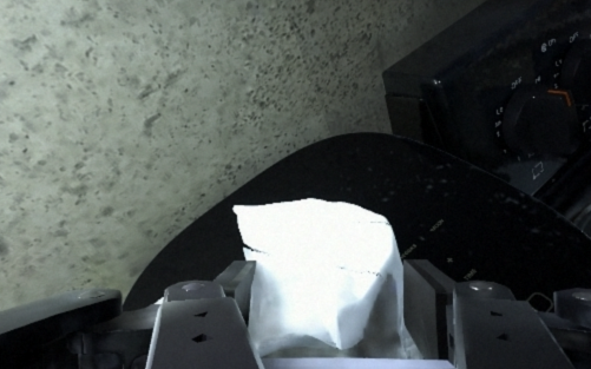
please estimate depth for point (x=204, y=202)
Answer:
0.337 m
please estimate depth for point (x=543, y=27)
Answer:
0.284 m
please estimate depth for point (x=110, y=279)
Answer:
0.323 m
please estimate depth for point (x=321, y=66)
Answer:
0.337 m
please estimate depth for point (x=14, y=203)
Answer:
0.262 m
please estimate depth for point (x=107, y=124)
Answer:
0.269 m
